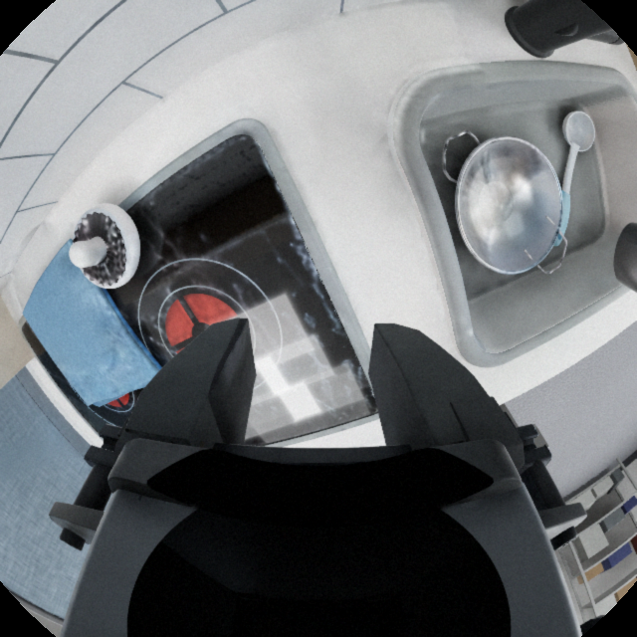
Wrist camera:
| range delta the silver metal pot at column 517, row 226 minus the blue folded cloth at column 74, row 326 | 0.033 metres |
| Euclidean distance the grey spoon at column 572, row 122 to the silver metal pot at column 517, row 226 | 0.123 metres |
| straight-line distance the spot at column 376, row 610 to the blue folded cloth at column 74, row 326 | 0.218 metres |
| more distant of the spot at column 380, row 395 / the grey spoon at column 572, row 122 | the grey spoon at column 572, row 122 |
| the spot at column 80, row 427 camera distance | 0.218 metres |
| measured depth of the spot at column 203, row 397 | 0.048 metres |
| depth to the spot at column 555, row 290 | 0.171 metres |
